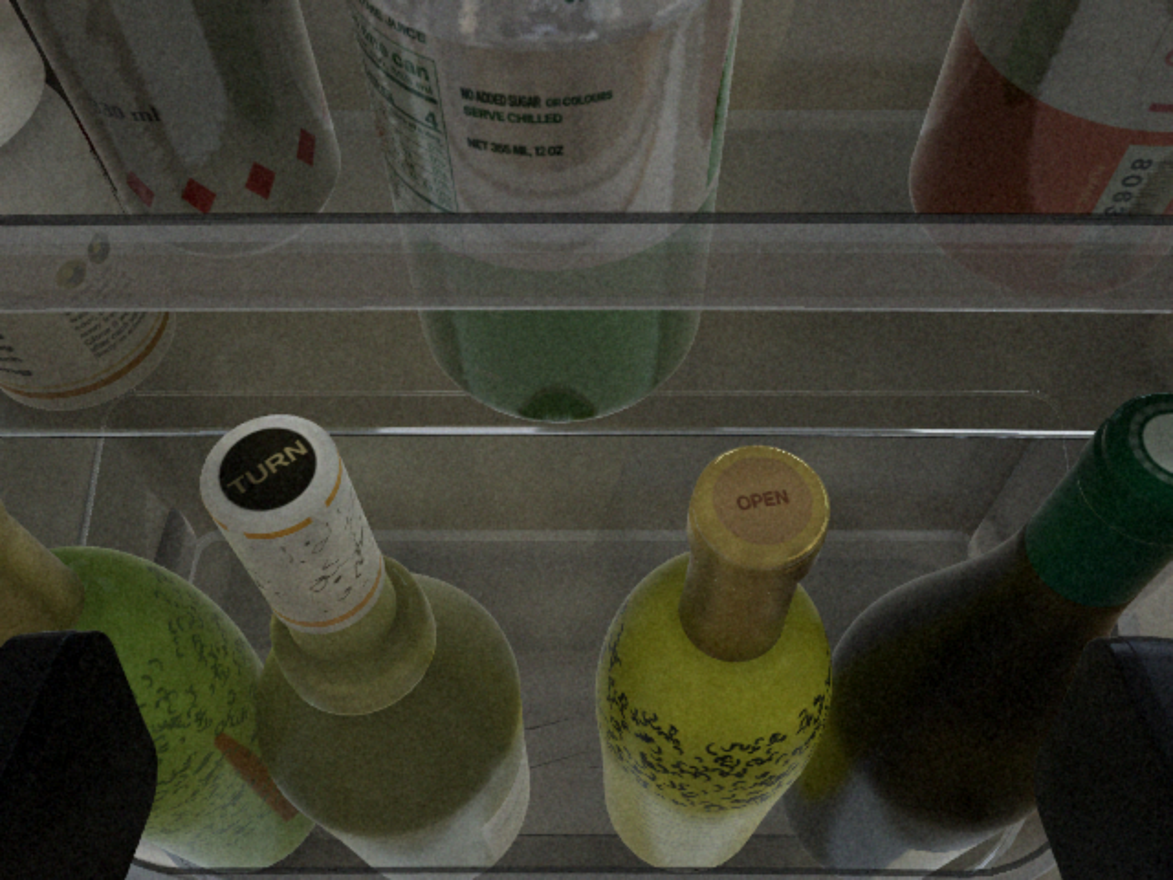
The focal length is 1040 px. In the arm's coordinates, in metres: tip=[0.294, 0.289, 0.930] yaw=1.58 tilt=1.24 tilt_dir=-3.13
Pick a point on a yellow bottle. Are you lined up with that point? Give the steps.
Yellow bottle: at (693, 651)
Where the gripper would land if it went straight down: below the image
Offset right in the image ~ 0.027 m
Offset up in the image ~ 0.058 m
Image right, in the arm's axes = (cos(yaw), sin(yaw)) = (cos(1.58), sin(1.58)) = (-0.009, 1.000)
Image up, in the arm's axes = (-sin(yaw), cos(yaw)) = (-1.000, -0.009)
Move = offset right * image right + offset up * image up = 0.027 * (-0.009, 1.000) + 0.058 * (-1.000, -0.009) = (-0.058, 0.026) m
New position = tip + move = (0.294, 0.289) + (-0.058, 0.026) = (0.236, 0.315) m
Length of the move = sqrt((-0.058)**2 + 0.026**2) = 0.064 m
Lined up (within 0.02 m)? 0.064 >= 0.02, so no
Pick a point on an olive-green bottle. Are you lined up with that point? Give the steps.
Olive-green bottle: at (360, 715)
Where the gripper would land if it went straight down: below the image
Offset right in the image ~ -0.064 m
Offset up in the image ~ 0.051 m
Image right, in the arm's axes = (cos(yaw), sin(yaw)) = (cos(1.58), sin(1.58)) = (-0.009, 1.000)
Image up, in the arm's axes = (-sin(yaw), cos(yaw)) = (-1.000, -0.009)
Move = offset right * image right + offset up * image up = -0.064 * (-0.009, 1.000) + 0.051 * (-1.000, -0.009) = (-0.050, -0.064) m
New position = tip + move = (0.294, 0.289) + (-0.050, -0.064) = (0.244, 0.225) m
Length of the move = sqrt((-0.050)**2 + (-0.064)**2) = 0.081 m
Lined up (within 0.02 m)? 0.081 >= 0.02, so no
